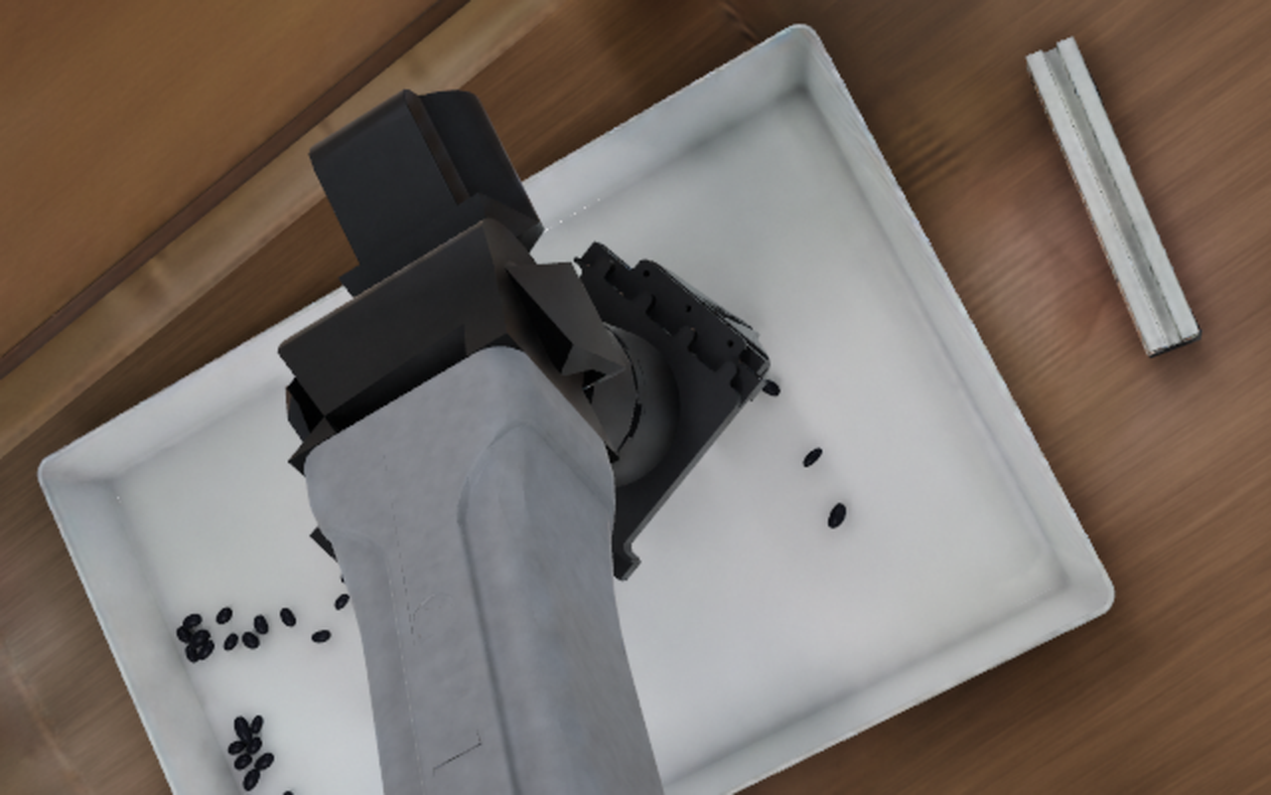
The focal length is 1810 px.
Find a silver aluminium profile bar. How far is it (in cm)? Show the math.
Pixel: (1144, 265)
Endpoints: (1048, 49), (1176, 347)
Span in pixels = √((1176 − 1048)² + (347 − 49)²) = 324 px
Actual span ≈ 12.4 cm
Depth = focal length × actual span ÷ span in pixels = 1810 × 12.4 ÷ 324 = 69.3 cm
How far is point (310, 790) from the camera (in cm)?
77.4
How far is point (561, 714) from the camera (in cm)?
37.0
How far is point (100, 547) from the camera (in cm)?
78.6
